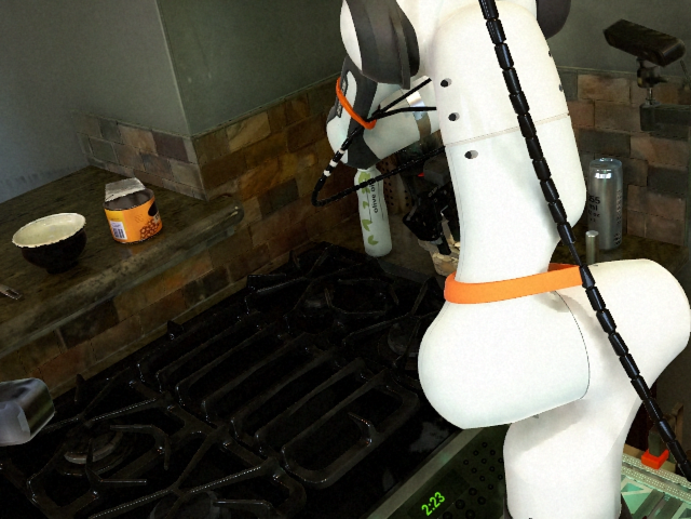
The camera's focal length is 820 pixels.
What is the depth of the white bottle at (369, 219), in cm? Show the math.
True size ≈ 5.0 cm
Opposite edges: (360, 221), (387, 217)
Size in pixels = √((387 - 360)² + (221 - 217)²) = 27 px
Distance from the camera = focal length · true size / size in pixels = 820 · 5.0 / 27 = 151.9 cm
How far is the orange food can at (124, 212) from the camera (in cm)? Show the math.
True size ≈ 8.2 cm
Opposite edges: (107, 217), (156, 203)
Size in pixels = √((156 - 107)² + (217 - 203)²) = 51 px
Distance from the camera = focal length · true size / size in pixels = 820 · 8.2 / 51 = 131.8 cm
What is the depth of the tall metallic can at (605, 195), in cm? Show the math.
True size ≈ 16.1 cm
Opposite edges: (605, 157), (605, 250)
Size in pixels = 250 - 157 = 93 px
Distance from the camera = focal length · true size / size in pixels = 820 · 16.1 / 93 = 142.0 cm
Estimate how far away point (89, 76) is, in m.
1.57
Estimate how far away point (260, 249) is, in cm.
156.0
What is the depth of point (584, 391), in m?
0.71
